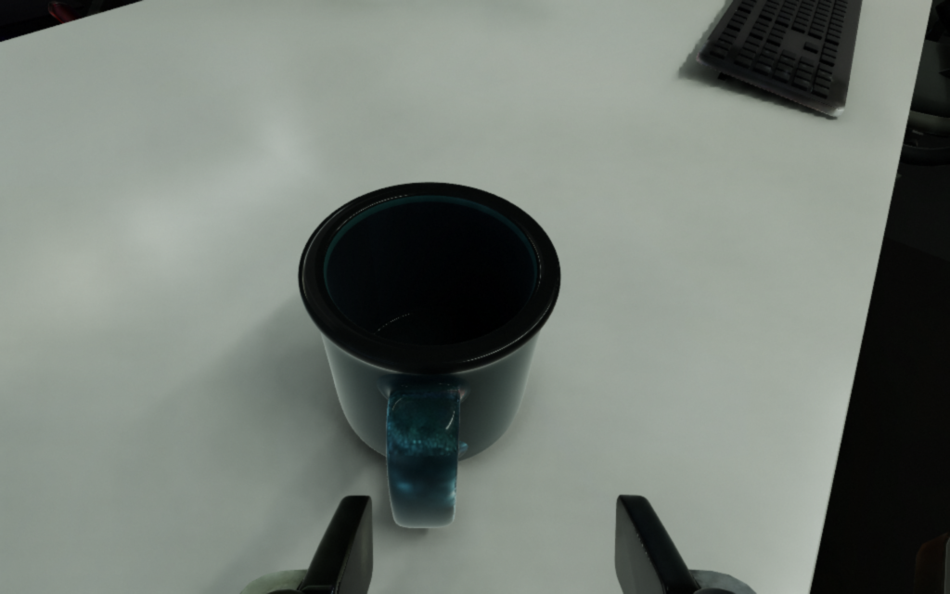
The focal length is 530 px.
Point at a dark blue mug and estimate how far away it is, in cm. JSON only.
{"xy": [424, 296], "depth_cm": 28.6}
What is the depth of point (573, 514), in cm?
23.7
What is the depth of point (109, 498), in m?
0.230
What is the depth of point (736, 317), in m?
0.322
